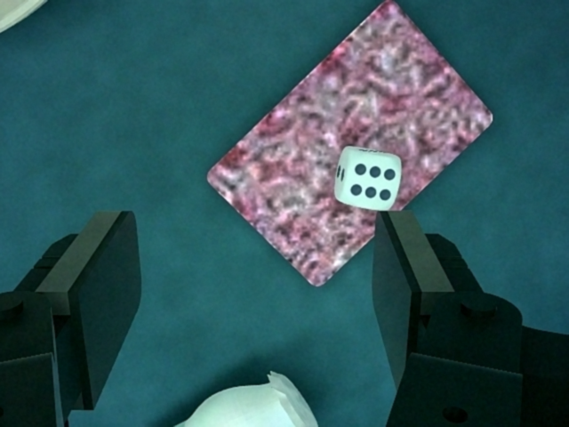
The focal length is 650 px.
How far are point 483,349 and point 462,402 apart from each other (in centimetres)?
1.9

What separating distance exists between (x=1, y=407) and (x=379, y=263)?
0.08 metres

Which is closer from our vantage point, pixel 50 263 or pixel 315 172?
pixel 50 263

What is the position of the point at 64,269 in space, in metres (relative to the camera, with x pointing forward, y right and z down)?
(0.106, -0.036, 0.009)

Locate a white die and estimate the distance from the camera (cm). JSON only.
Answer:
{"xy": [360, 167], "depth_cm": 20.1}

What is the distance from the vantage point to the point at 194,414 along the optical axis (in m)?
0.21

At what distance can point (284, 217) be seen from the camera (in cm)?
22.0

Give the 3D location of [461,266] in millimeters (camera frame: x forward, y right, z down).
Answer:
(116, 32, 9)

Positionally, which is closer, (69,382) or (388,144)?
(69,382)

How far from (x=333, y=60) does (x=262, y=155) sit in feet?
0.13

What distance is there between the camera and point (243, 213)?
0.22 metres

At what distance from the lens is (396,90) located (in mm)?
214

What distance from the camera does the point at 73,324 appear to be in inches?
3.96

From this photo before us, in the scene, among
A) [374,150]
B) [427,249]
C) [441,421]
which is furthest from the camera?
[374,150]

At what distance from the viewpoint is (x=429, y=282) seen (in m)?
0.10

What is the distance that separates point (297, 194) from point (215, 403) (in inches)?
2.90

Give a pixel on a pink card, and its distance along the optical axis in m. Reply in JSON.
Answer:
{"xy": [281, 161], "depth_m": 0.216}

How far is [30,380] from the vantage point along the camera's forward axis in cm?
6.8

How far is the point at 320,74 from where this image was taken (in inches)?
8.31
